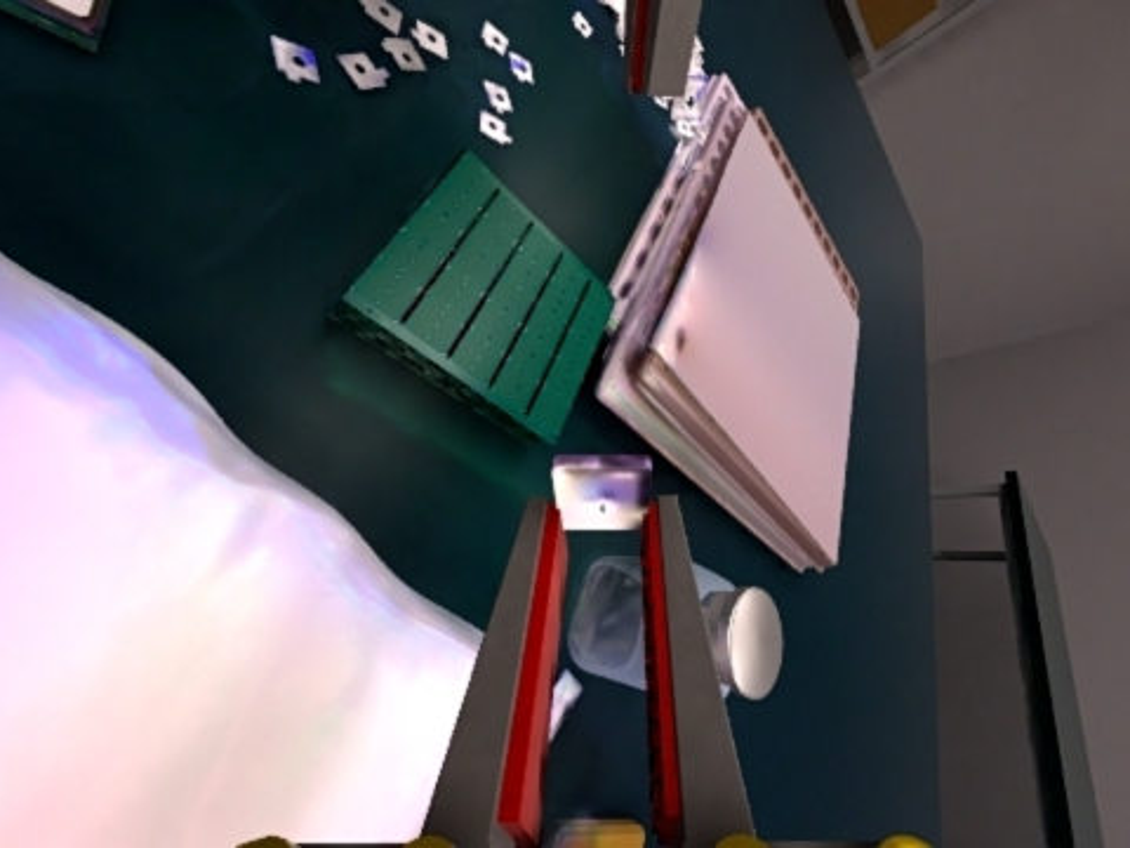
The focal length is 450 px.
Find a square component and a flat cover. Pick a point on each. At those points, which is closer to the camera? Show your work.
Square component: pixel (606, 493), depth: about 9.8 cm
Flat cover: pixel (768, 312), depth: about 43.9 cm
Compare the depths: 9.8 < 43.9
Closer to the camera: square component
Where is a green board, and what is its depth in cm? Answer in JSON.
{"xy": [427, 328], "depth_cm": 21.0}
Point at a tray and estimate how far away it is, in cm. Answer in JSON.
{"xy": [667, 392], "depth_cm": 31.2}
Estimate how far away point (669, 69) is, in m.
0.192
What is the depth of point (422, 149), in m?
0.263
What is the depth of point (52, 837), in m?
0.116
